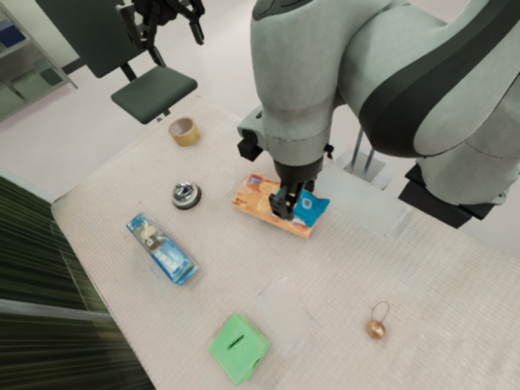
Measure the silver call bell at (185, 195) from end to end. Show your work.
Real size ~ 7.5 cm
Opposite edges: (172, 194), (201, 197)
Size in pixels = sqrt((201 - 172)**2 + (197 - 194)**2) = 29 px
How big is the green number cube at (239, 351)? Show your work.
Real size ~ 8.3 cm
Opposite edges: (217, 335), (257, 363)
Size in pixels = sqrt((257 - 217)**2 + (363 - 335)**2) = 49 px
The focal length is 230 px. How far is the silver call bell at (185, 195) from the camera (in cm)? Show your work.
Distance = focal length * real size / size in pixels = 230 * 7.5 / 29 = 59.5 cm
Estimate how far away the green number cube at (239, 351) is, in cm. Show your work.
Distance = focal length * real size / size in pixels = 230 * 8.3 / 49 = 39.0 cm
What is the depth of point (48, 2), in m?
1.15
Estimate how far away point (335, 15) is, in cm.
18.4
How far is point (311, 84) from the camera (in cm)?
21.4
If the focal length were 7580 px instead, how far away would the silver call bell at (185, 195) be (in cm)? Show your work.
Distance = focal length * real size / size in pixels = 7580 * 7.5 / 29 = 1960.3 cm
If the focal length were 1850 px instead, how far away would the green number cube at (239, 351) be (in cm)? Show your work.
Distance = focal length * real size / size in pixels = 1850 * 8.3 / 49 = 313.4 cm
